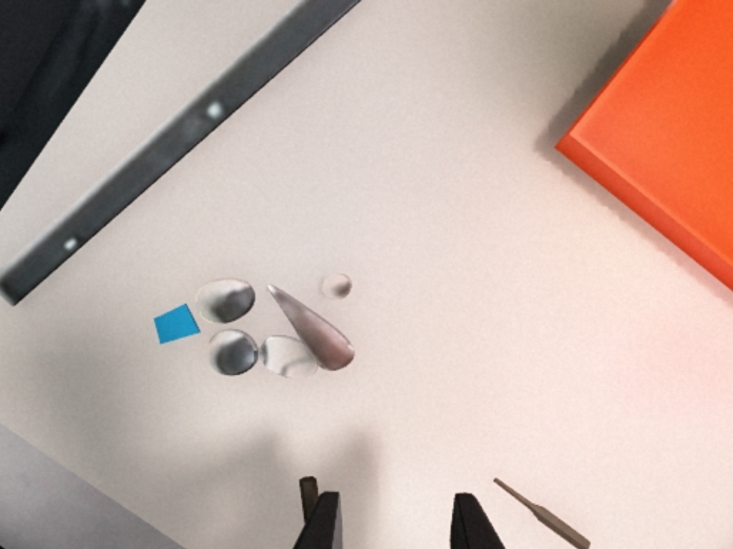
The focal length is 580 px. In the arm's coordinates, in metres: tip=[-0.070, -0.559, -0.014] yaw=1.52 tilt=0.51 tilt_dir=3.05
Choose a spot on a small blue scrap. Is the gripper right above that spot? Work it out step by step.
Small blue scrap: pixel (181, 327)
Where the gripper would land: (388, 426)
Error right in the picture ≈ -0.051 m
Error up in the picture ≈ 0.026 m
Picture right, in the arm's axes = (cos(yaw), sin(yaw)) = (cos(1.52), sin(1.52)) = (0.051, 0.999)
Picture up, in the arm's axes = (-sin(yaw), cos(yaw)) = (-0.999, 0.051)
Move = error right × picture right + error up × picture up = -0.051 × (0.051, 0.999) + 0.026 × (-0.999, 0.051) = (-0.029, -0.050) m
Goal = tip + move = (-0.070, -0.559) + (-0.029, -0.050) = (-0.099, -0.609) m
Distance to move = √((-0.029)² + (-0.050)²) = 0.058 m
Lined up (within 0.02 m)? 0.058 ≥ 0.02, so no
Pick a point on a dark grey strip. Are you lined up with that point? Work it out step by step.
Dark grey strip: pixel (33, 261)
Where the gripper would land: (388, 426)
Error right in the picture ≈ -0.086 m
Error up in the picture ≈ 0.043 m
Picture right, in the arm's axes = (cos(yaw), sin(yaw)) = (cos(1.52), sin(1.52)) = (0.051, 0.999)
Picture up, in the arm's axes = (-sin(yaw), cos(yaw)) = (-0.999, 0.051)
Move = error right × picture right + error up × picture up = -0.086 × (0.051, 0.999) + 0.043 × (-0.999, 0.051) = (-0.047, -0.084) m
Goal = tip + move = (-0.070, -0.559) + (-0.047, -0.084) = (-0.117, -0.643) m
Distance to move = √((-0.047)² + (-0.084)²) = 0.096 m
Lined up (within 0.02 m)? 0.096 ≥ 0.02, so no
